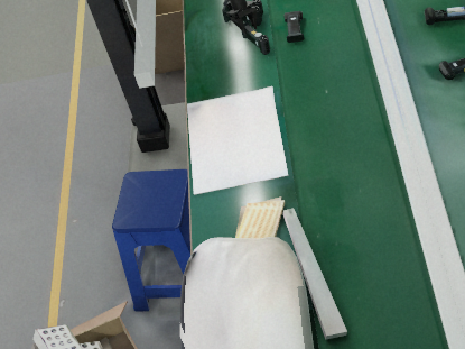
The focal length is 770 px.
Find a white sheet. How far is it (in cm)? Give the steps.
Location: (248, 120)
Edge pixels: (190, 149), (279, 131)
Size in pixels = √((279 - 190)² + (149 - 131)²) = 91 px
True size ≈ 31.7 cm
Depth = focal length × true size / size in pixels = 770 × 31.7 / 91 = 268.2 cm
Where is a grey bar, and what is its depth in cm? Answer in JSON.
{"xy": [326, 305], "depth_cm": 221.4}
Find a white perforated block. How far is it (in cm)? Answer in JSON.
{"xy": [52, 341], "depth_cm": 261.7}
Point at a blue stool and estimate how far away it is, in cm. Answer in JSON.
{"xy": [160, 208], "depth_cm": 288.1}
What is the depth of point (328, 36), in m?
2.982
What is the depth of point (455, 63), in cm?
273.5
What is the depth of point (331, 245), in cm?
237.8
